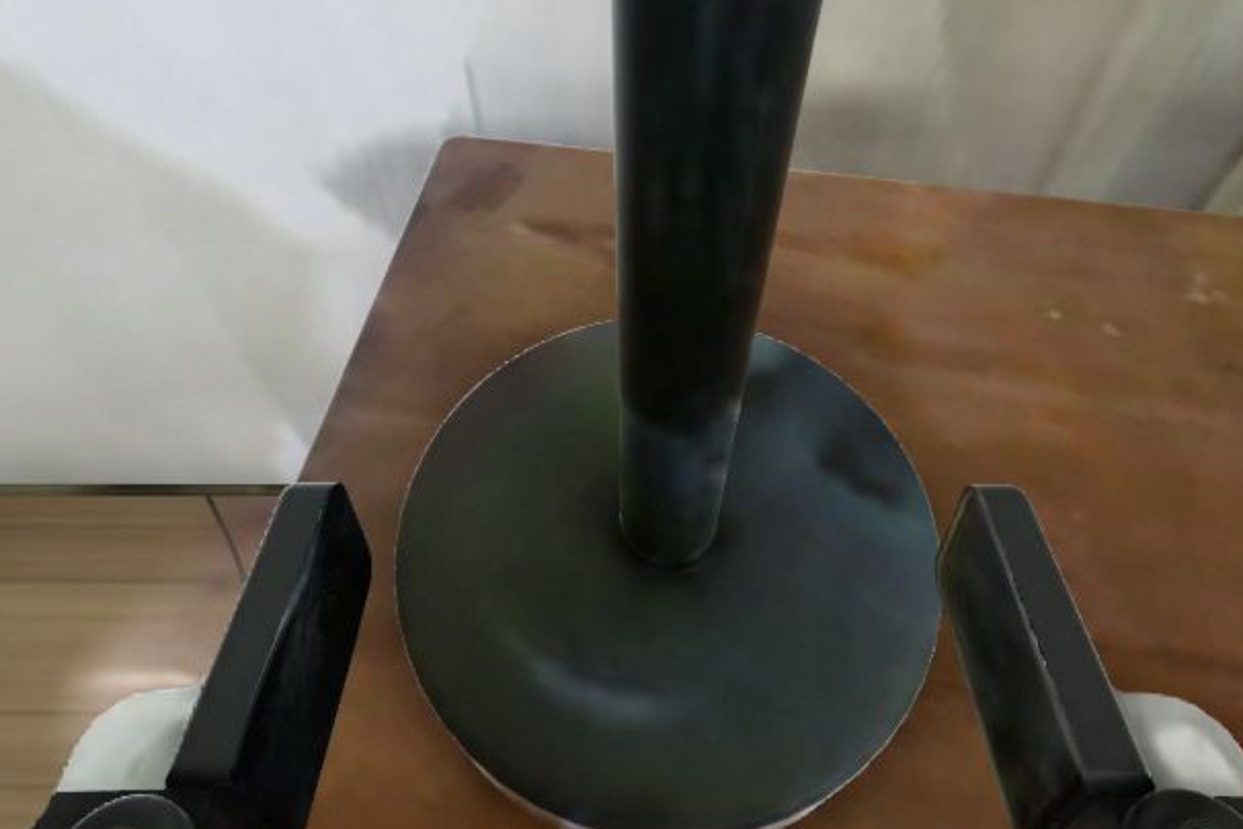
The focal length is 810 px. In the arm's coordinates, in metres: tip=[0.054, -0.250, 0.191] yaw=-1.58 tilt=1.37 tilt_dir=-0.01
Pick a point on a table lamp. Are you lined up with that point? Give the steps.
Table lamp: at (620, 522)
Where the gripper would land, going straight down: (643, 654)
Gap right in the image ≈ -0.005 m
Gap up in the image ≈ 0.034 m
Image right, in the arm's axes = (cos(yaw), sin(yaw)) = (cos(-1.58), sin(-1.58)) = (-0.009, -1.000)
Image up, in the arm's axes = (-sin(yaw), cos(yaw)) = (1.000, -0.009)
Move = gap right × image right + gap up × image up = -0.005 × (-0.009, -1.000) + 0.034 × (1.000, -0.009) = (0.034, 0.005) m
Target = tip + move = (0.054, -0.250) + (0.034, 0.005) = (0.088, -0.245) m
Length of the move = √(0.034² + 0.005²) = 0.034 m
Lined up (within 0.02 m)? 0.034 ≥ 0.02, so no
